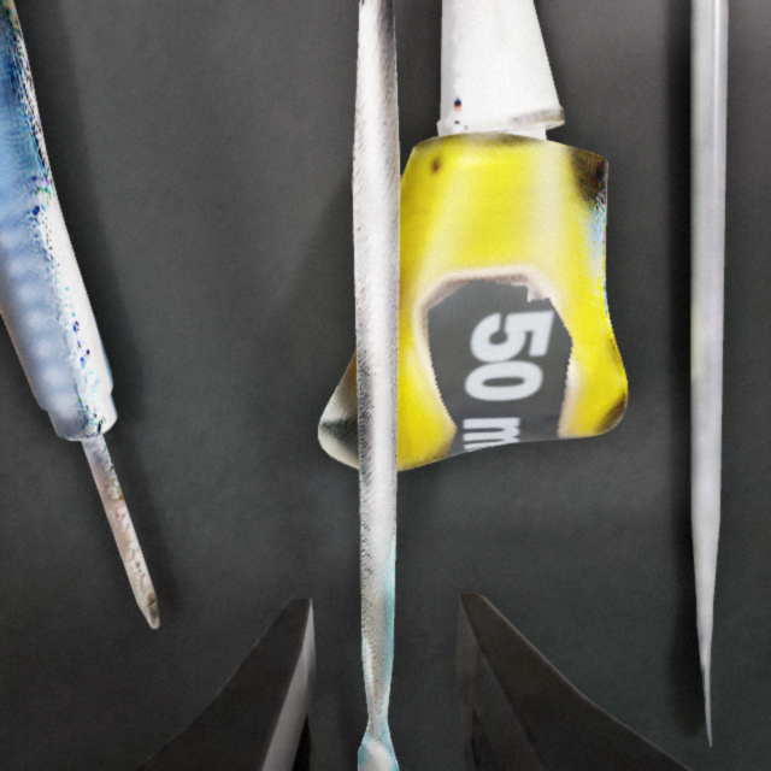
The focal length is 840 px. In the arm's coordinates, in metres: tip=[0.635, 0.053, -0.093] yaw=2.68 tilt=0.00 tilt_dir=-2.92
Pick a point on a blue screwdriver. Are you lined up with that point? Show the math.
Blue screwdriver: at (29, 289)
Going straight down, the gripper lands at: (384, 606)
Error right in the image ≈ -0.043 m
Error up in the image ≈ 0.047 m
Image right, in the arm's axes = (cos(yaw), sin(yaw)) = (cos(2.68), sin(2.68)) = (-0.895, 0.445)
Image up, in the arm's axes = (-sin(yaw), cos(yaw)) = (-0.445, -0.895)
Move = error right × image right + error up × image up = -0.043 × (-0.895, 0.445) + 0.047 × (-0.445, -0.895) = (0.018, -0.061) m
New position = tip + move = (0.635, 0.053) + (0.018, -0.061) = (0.653, -0.008) m
Length of the move = √(0.018² + (-0.061)²) = 0.064 m
Lined up (within 0.02 m)? 0.064 ≥ 0.02, so no
